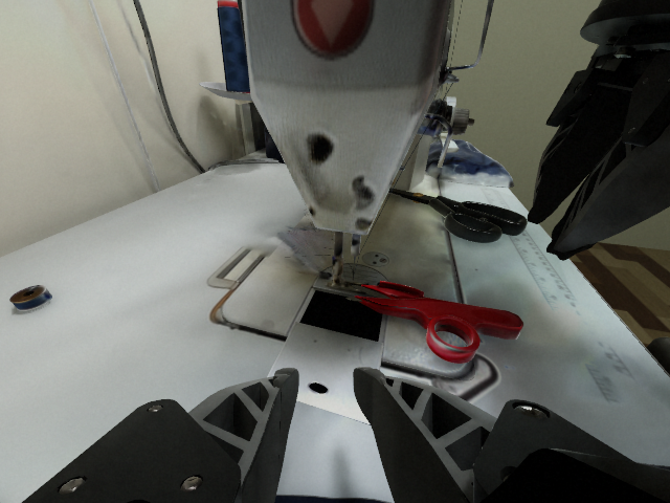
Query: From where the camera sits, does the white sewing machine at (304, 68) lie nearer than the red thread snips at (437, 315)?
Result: Yes.
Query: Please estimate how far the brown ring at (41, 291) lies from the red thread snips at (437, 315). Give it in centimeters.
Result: Roughly 29.8 cm.
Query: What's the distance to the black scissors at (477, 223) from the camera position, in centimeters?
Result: Roughly 32.0 cm.
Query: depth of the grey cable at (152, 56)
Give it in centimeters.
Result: Roughly 34.3 cm.
